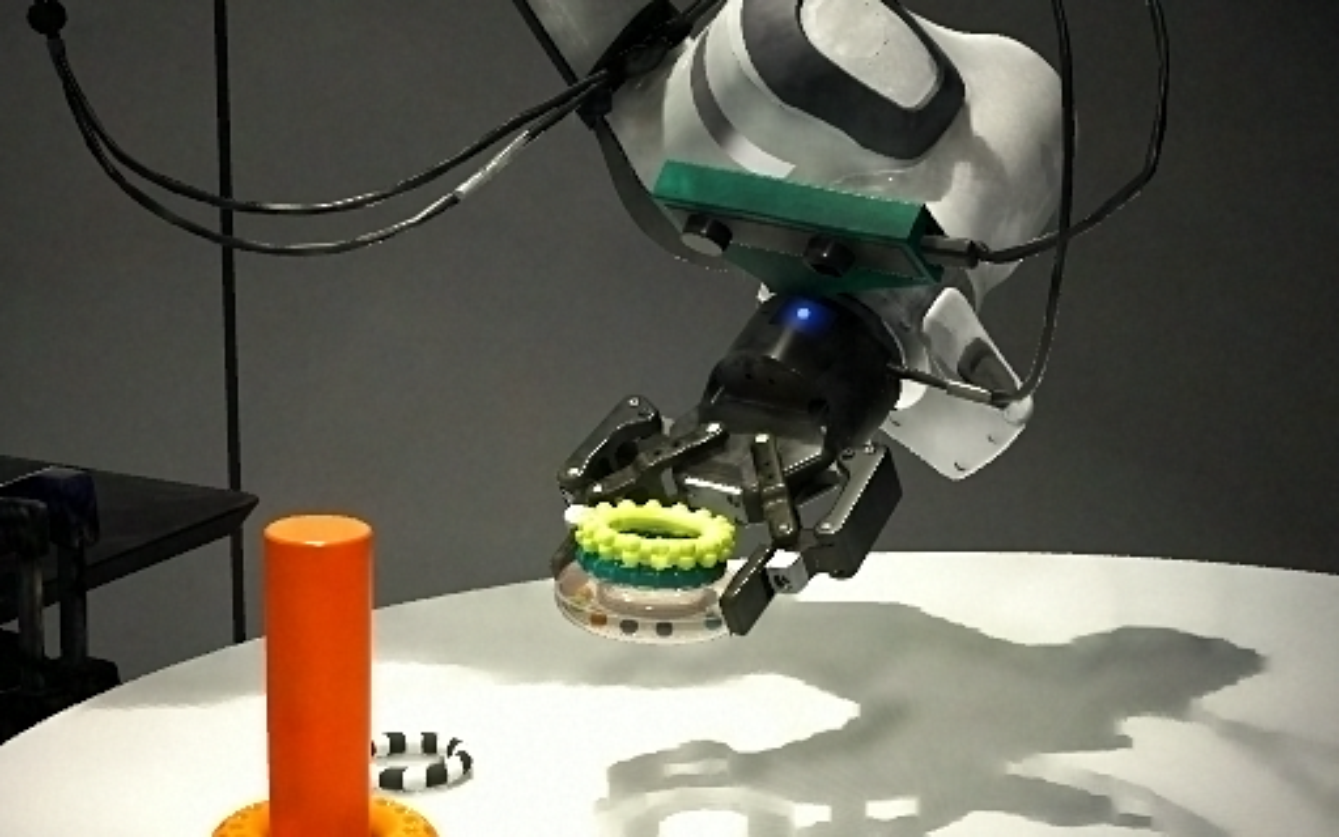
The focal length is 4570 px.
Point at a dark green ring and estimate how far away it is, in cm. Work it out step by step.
Location: (649, 579)
Endpoints: (578, 563), (721, 578)
Apparent size = sqrt((721 - 578)^2 + (578 - 563)^2) = 144 px
True size ≈ 6.1 cm
Distance from the camera = focal length * true size / apparent size = 4570 * 6.1 / 144 = 193.6 cm
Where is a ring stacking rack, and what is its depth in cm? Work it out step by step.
Location: (312, 715)
Endpoints: (266, 676), (370, 676)
Apparent size = 370 - 266 = 104 px
True size ≈ 3.9 cm
Distance from the camera = focal length * true size / apparent size = 4570 * 3.9 / 104 = 171.4 cm
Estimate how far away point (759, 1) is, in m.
2.060
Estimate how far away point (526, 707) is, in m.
2.127
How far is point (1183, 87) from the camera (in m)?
3.494
